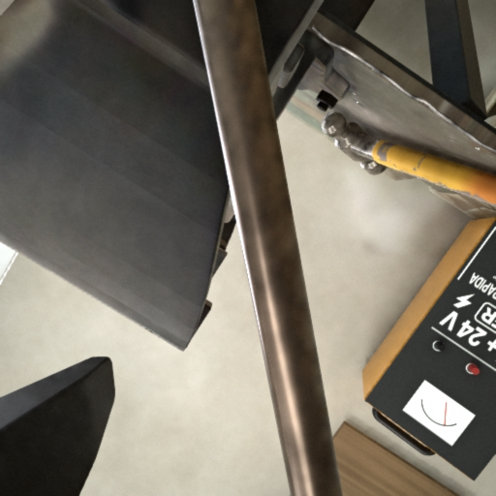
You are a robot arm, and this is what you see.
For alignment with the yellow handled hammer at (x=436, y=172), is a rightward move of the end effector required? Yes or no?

Yes

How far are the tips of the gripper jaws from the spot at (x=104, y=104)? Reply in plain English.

approx 10.1 centimeters

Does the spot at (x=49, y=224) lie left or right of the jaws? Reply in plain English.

Left for the spot at (x=49, y=224).

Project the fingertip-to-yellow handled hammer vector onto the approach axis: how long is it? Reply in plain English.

About 32.8 centimeters along the axis.

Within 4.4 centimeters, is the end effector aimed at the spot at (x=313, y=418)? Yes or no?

Yes

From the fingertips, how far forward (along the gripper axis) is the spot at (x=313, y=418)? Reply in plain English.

Estimated 1.4 centimeters.

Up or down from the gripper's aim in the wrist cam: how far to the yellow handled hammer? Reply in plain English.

It's 1.6 centimeters up.

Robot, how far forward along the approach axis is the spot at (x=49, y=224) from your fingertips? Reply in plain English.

6.7 centimeters.

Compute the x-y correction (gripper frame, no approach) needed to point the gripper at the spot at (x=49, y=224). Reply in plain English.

It's 8.6 centimeters left and 2.1 centimeters up in the gripper's frame.

